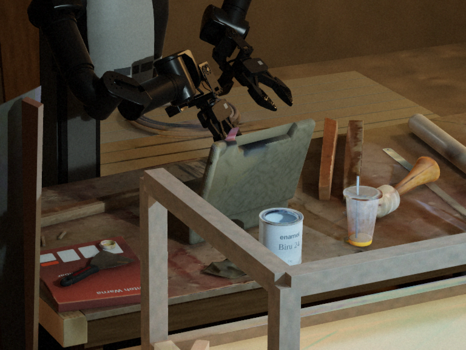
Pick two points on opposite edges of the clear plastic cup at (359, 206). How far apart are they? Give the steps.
True span ~ 15.3 cm
Endpoints: (350, 244), (364, 186)
Apparent span = sqrt((364 - 350)**2 + (244 - 186)**2) = 60 px
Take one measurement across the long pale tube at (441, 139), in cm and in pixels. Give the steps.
True span ~ 5.8 cm
Endpoints: (434, 149), (447, 133)
Apparent span = sqrt((447 - 434)**2 + (149 - 133)**2) = 21 px
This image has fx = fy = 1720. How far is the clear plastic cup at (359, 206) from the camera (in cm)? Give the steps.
Depth = focal length * true span / apparent span = 1720 * 15.3 / 60 = 438.6 cm
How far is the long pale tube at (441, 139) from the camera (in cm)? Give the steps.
Depth = focal length * true span / apparent span = 1720 * 5.8 / 21 = 475.0 cm
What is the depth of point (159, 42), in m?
4.625
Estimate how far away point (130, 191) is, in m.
4.635
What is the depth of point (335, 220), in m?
4.549
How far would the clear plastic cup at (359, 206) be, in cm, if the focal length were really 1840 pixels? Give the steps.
Depth = focal length * true span / apparent span = 1840 * 15.3 / 60 = 469.2 cm
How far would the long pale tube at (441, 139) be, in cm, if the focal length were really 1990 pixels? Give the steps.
Depth = focal length * true span / apparent span = 1990 * 5.8 / 21 = 549.6 cm
